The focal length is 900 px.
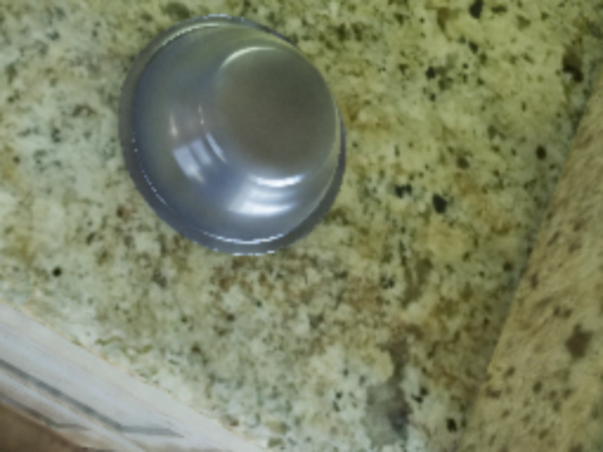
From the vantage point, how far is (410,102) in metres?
0.581

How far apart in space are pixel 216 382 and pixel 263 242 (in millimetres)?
83

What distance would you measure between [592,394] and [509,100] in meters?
0.227

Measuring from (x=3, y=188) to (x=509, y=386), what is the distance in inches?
12.19

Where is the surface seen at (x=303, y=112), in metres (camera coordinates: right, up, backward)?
(0.001, 0.061, -0.485)

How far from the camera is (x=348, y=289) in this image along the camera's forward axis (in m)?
0.535

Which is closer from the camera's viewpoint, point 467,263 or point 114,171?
point 114,171

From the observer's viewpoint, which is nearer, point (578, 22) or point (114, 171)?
point (114, 171)

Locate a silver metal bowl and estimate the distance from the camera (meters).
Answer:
(209, 117), 0.460 meters

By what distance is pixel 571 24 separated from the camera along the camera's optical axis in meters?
0.661

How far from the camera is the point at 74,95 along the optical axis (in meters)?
0.480

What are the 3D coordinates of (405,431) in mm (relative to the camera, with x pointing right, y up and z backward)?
(62, -123, -535)

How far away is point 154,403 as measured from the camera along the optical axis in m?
0.623

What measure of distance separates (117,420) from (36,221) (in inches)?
17.98

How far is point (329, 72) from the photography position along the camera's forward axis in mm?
557

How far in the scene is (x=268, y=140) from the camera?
47.2 cm

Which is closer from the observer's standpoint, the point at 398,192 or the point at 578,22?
the point at 398,192

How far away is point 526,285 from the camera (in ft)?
1.924
